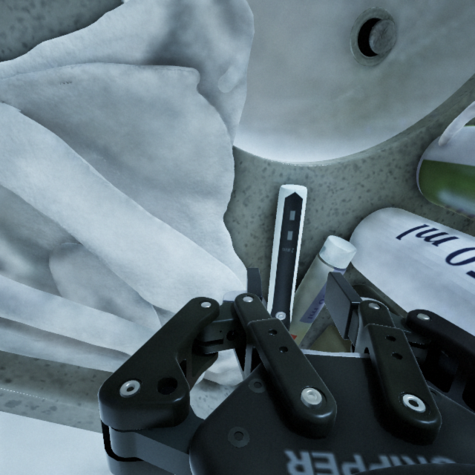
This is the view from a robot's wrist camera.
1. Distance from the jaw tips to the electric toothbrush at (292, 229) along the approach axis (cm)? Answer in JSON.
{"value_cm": 7.5}
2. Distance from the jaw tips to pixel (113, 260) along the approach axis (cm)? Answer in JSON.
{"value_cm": 1.2}
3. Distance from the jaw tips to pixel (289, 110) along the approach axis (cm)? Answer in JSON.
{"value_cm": 23.1}
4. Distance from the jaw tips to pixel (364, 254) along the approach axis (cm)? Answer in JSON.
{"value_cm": 8.5}
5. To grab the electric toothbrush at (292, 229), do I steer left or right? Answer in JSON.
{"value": "right"}
